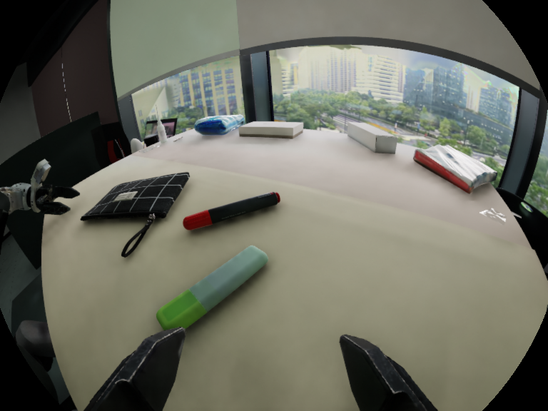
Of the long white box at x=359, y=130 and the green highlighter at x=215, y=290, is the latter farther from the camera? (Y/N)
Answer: N
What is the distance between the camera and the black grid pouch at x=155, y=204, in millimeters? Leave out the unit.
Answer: 267
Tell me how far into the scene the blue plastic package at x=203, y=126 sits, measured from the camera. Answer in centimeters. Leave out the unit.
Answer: 65.8
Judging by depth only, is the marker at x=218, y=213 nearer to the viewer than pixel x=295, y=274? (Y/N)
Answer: N
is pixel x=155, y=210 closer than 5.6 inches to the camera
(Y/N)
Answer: N
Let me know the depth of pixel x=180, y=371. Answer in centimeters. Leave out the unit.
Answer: 9.8
